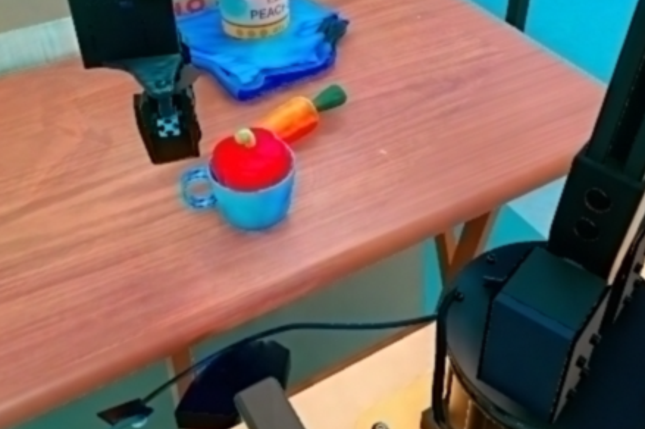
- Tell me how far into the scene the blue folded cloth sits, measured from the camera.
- 573 mm
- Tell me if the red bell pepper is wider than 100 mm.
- no
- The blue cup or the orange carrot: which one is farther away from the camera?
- the orange carrot
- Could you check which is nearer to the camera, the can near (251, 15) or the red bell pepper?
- the red bell pepper
